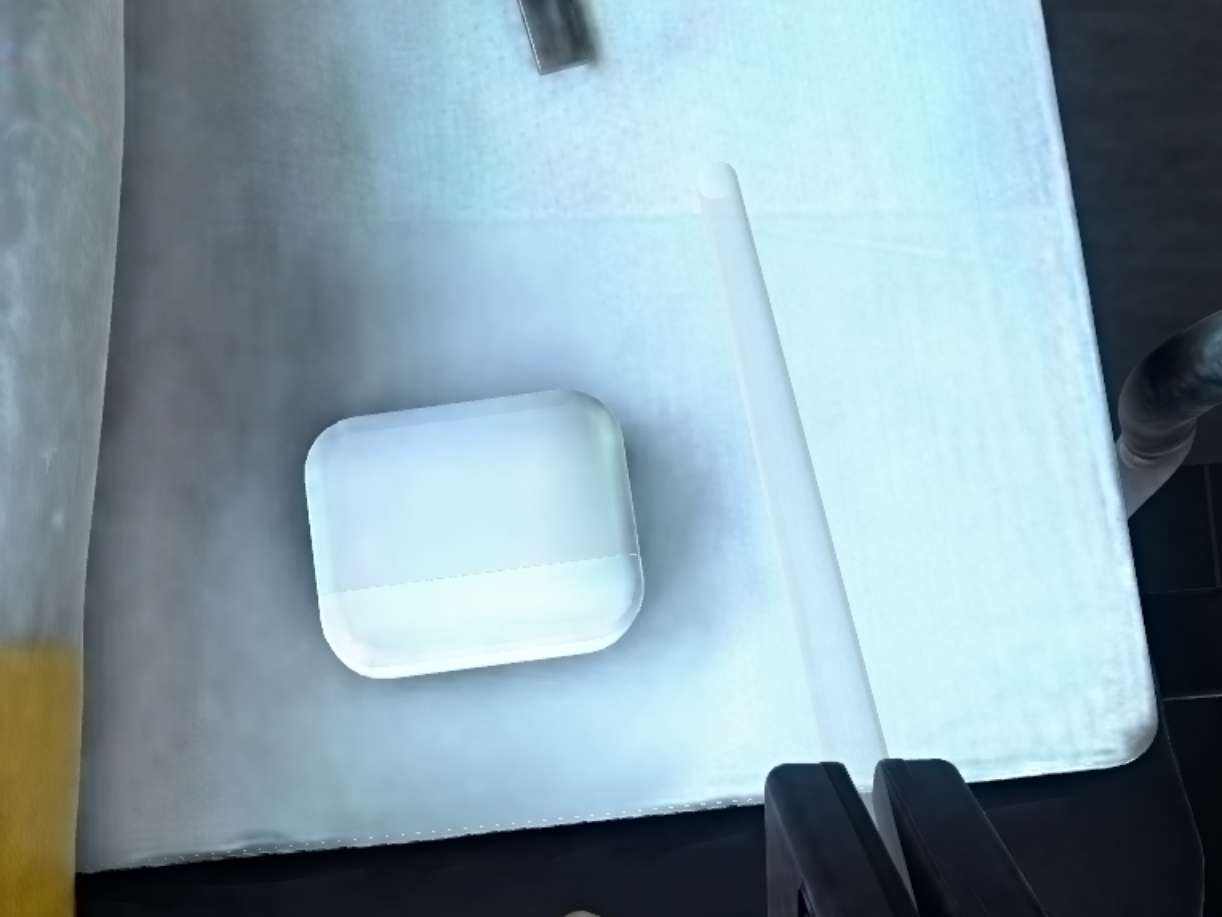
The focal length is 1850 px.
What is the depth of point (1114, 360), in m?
1.06
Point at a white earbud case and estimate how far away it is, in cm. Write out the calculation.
Location: (483, 562)
Edge pixels: (313, 555), (633, 513)
Span in the image = √((633 - 313)² + (555 - 513)²) = 323 px
Actual span ≈ 5.2 cm
Depth = focal length · actual span / span in the image = 1850 · 5.2 / 323 = 29.8 cm
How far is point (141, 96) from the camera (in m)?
0.34
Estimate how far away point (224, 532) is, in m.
0.32
